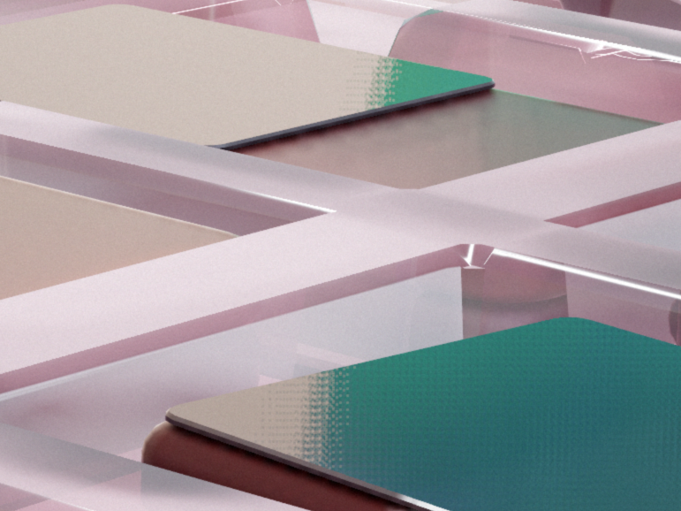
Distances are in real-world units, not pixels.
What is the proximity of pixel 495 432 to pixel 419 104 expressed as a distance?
0.411ft

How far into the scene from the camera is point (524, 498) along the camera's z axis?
0.33m

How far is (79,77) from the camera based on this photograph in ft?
1.56

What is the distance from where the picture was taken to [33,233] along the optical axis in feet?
1.35

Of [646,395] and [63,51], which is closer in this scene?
[646,395]

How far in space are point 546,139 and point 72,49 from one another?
0.205 feet

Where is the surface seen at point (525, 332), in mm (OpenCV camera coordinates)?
(16, 7, 379)

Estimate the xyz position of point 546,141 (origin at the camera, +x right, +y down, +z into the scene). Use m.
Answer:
(0.022, -0.012, 0.457)

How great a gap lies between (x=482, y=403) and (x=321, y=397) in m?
0.01

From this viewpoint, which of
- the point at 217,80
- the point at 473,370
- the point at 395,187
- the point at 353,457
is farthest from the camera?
the point at 217,80

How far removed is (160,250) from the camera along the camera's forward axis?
40.7 centimetres

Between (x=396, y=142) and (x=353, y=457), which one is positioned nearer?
(x=353, y=457)

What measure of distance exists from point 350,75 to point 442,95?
0.042 feet

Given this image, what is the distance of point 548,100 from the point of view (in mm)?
477

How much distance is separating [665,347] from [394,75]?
0.11 meters

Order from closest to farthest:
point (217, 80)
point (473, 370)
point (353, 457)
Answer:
point (353, 457)
point (473, 370)
point (217, 80)

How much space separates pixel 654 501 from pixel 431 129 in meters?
0.13

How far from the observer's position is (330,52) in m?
0.49

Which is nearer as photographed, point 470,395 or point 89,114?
point 470,395

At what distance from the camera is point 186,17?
0.51m

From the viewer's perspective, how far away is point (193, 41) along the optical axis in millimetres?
497

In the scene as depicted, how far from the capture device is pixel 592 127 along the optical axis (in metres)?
0.46

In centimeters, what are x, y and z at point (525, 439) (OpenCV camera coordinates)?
(1.5, 1.5, 34.8)
